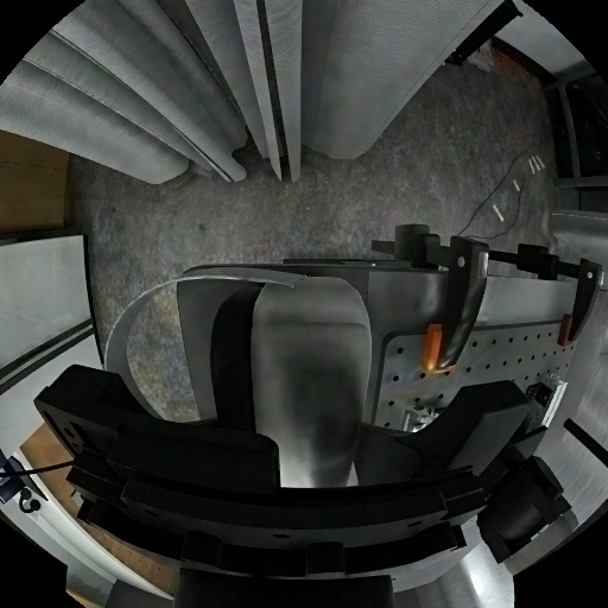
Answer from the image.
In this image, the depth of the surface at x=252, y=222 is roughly 111.5 cm.
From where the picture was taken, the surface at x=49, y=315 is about 78.9 cm away.
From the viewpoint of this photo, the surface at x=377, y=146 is 102.8 cm away.
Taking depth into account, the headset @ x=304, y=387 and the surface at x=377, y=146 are 125.7 cm apart.
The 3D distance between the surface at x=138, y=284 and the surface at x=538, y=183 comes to 250.2 cm.
